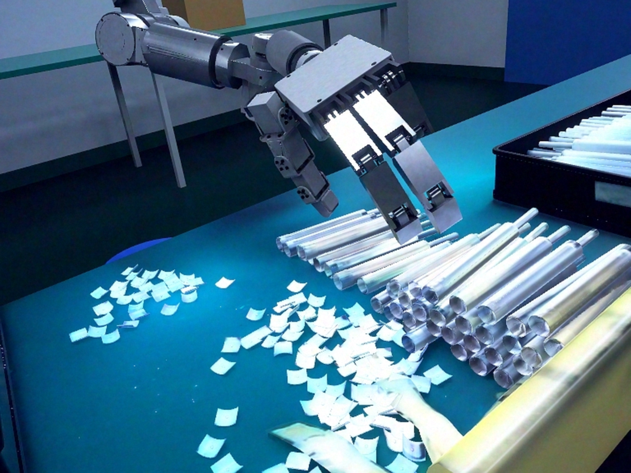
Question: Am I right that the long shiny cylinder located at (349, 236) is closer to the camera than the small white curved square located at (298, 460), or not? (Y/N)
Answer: N.

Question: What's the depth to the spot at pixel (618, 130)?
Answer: 24.2 in.

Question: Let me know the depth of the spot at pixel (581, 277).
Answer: 14.1 in.

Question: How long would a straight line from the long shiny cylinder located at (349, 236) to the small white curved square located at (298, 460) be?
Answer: 10.2 in.

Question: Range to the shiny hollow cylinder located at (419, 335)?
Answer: 15.6 in.

